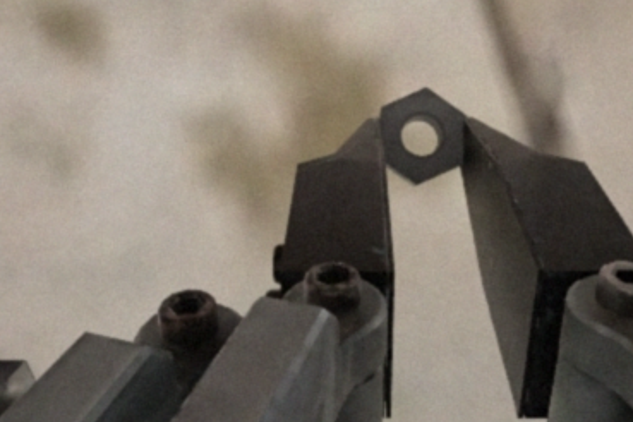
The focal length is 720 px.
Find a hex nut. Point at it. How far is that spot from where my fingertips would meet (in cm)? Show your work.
Where the fingertips would meet: pixel (418, 130), depth ≈ 13.2 cm
Hex nut: pixel (448, 151), depth ≈ 12.4 cm
Ahead = object depth - fingertip depth = 12.4 - 13.2 = -0.8 cm
Right of the fingertips ≈ 0.4 cm
Down from the fingertips ≈ 0.4 cm
Straight-line distance = √(ahead² + right² + down²) = √((-0.8)² + 0.4² + 0.4²) = 1.0 cm
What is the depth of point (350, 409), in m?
0.067
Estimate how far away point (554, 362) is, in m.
0.079
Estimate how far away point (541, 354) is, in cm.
7.8
